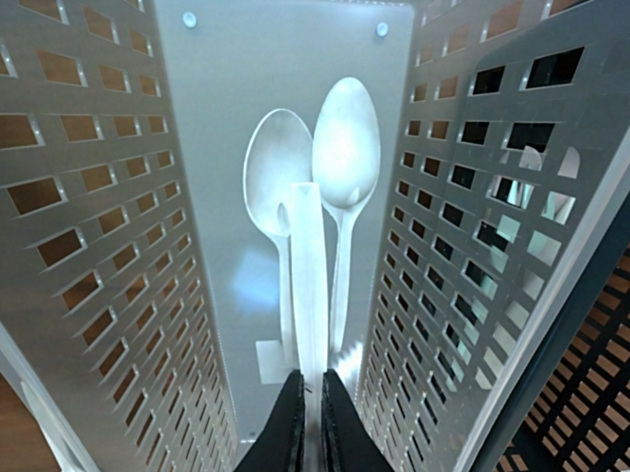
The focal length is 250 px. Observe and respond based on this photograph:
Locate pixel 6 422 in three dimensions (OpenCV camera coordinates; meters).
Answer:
(-0.246, 0.149, 0.200)

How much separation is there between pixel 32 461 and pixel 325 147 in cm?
36.9

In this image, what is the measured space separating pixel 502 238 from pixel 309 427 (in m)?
0.11

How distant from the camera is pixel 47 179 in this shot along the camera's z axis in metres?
0.12

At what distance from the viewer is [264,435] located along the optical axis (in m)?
0.07

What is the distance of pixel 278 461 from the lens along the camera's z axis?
0.06 metres

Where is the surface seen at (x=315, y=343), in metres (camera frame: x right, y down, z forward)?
(0.000, 0.041, 0.095)

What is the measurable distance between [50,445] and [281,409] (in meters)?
0.26

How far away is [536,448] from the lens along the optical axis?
19.4 centimetres

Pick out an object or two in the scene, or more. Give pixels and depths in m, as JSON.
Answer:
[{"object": "white plastic spoon", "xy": [345, 179], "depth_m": 0.112}, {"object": "clear plastic basket", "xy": [261, 69], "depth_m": 0.109}]

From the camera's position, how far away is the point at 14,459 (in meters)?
0.22

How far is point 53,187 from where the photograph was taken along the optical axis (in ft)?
0.42

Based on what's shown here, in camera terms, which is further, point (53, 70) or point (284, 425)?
point (53, 70)

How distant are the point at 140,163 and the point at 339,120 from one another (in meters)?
0.10

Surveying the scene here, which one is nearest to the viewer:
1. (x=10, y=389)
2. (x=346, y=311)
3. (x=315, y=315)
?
(x=315, y=315)

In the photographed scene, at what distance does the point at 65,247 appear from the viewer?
141 millimetres

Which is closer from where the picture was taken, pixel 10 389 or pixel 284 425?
pixel 284 425

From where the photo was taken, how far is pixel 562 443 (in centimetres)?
26.8
